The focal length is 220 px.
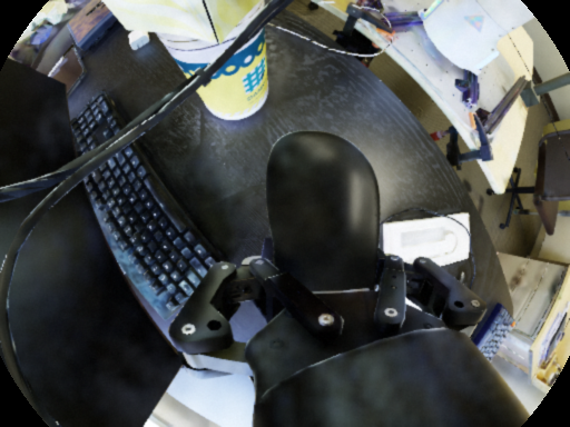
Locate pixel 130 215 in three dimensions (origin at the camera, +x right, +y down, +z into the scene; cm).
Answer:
(-24.1, 0.3, 28.4)

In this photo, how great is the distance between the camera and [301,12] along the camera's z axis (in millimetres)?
1008

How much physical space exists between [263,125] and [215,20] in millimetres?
233

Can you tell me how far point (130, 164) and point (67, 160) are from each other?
11.2cm

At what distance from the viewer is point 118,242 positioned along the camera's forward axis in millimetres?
288

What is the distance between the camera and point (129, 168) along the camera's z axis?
0.285 m

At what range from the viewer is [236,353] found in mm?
68

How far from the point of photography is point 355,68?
32.7 cm

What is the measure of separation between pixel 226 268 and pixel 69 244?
22.5 cm

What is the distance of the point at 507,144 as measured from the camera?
0.325m

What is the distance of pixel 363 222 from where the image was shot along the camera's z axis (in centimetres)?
12.5

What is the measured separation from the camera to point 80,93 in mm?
299

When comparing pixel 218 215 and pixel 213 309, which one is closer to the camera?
pixel 213 309

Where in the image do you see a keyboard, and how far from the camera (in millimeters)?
[493, 327], 339 millimeters

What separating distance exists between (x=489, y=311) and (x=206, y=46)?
2.563ft

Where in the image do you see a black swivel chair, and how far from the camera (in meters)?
(511, 190), 1.008 meters

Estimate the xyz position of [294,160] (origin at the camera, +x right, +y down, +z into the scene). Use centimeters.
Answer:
(0.6, -3.2, 12.9)

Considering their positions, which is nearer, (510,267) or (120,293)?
(120,293)

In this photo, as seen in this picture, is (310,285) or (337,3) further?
(337,3)
